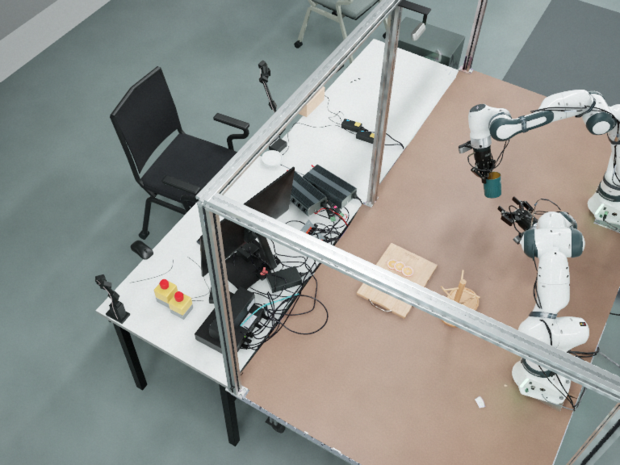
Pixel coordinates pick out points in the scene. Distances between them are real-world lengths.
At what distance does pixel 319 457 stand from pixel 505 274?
124.2 cm

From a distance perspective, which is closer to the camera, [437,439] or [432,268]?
[437,439]

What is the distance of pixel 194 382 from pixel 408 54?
2.251 meters

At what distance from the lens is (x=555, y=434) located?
268.9 centimetres

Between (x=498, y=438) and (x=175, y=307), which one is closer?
(x=498, y=438)

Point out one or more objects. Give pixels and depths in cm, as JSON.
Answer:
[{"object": "teal cup", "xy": [491, 190], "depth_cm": 315.9}, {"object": "power supply", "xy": [338, 191], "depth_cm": 338.9}]

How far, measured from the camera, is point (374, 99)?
3.910m

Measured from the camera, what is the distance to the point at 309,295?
3.064 m

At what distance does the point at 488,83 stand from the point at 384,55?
1.468 metres

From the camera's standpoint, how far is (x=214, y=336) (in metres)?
2.860

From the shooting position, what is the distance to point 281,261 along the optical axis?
319.3cm

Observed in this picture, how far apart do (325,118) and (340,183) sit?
1.787 ft

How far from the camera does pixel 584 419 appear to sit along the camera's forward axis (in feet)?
11.561

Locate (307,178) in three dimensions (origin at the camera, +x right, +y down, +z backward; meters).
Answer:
(-0.014, -0.264, -3.437)

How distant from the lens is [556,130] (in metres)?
3.770

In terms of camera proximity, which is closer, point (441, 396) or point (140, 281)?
point (441, 396)

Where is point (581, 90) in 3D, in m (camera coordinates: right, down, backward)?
(1.120, -0.584, -2.887)

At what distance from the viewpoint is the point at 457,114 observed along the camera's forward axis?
383.3 centimetres
